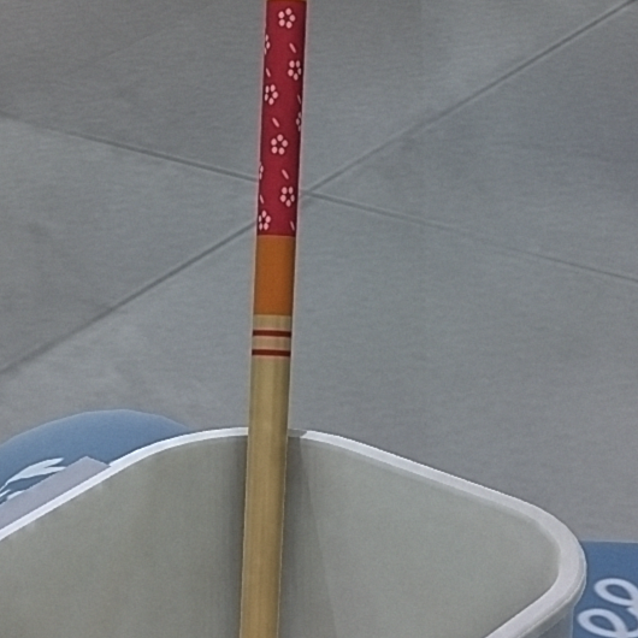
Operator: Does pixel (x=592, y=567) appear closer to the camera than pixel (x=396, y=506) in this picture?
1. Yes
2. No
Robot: 2
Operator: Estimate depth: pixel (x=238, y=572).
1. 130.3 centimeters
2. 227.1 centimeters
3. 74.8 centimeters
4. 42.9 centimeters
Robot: 4
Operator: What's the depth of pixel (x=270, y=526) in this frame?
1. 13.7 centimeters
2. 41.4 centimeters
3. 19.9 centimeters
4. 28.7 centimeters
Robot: 2
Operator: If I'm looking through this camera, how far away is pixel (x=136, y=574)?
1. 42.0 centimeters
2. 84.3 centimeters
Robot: 1
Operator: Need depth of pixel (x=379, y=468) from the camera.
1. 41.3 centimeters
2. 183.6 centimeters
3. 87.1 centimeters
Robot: 1
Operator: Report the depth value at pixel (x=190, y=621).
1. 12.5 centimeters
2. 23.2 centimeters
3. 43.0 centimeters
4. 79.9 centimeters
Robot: 3
